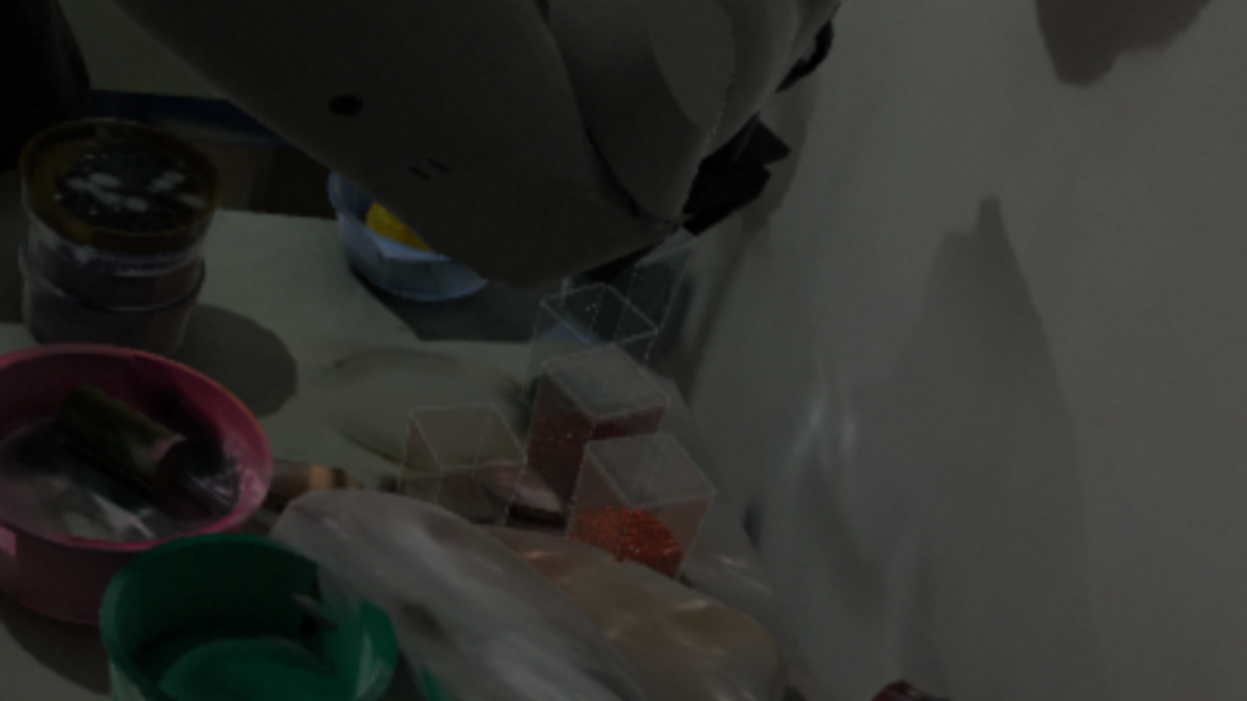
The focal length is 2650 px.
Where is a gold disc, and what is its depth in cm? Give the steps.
Location: (131, 175)
Edges: (19, 169), (219, 202)
Size in the image = sqrt((219 - 19)^2 + (202 - 169)^2) = 203 px
Actual size ≈ 10.5 cm
Depth = focal length * actual size / size in the image = 2650 * 10.5 / 203 = 137.1 cm
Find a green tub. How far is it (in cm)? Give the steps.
Location: (190, 674)
Edges: (112, 685), (386, 685)
Size in the image = 386 - 112 = 274 px
Actual size ≈ 11.6 cm
Depth = focal length * actual size / size in the image = 2650 * 11.6 / 274 = 112.2 cm
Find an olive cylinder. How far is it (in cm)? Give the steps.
Location: (103, 423)
Edges: (63, 403), (182, 473)
Size in the image = sqrt((182 - 63)^2 + (473 - 403)^2) = 138 px
Actual size ≈ 6.5 cm
Depth = focal length * actual size / size in the image = 2650 * 6.5 / 138 = 124.8 cm
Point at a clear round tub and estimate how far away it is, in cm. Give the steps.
Location: (97, 277)
Edges: (28, 248), (201, 259)
Size in the image = sqrt((201 - 28)^2 + (259 - 248)^2) = 173 px
Actual size ≈ 9.0 cm
Depth = focal length * actual size / size in the image = 2650 * 9.0 / 173 = 137.9 cm
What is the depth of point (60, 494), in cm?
123.9
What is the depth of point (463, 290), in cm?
150.5
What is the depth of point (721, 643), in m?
1.274
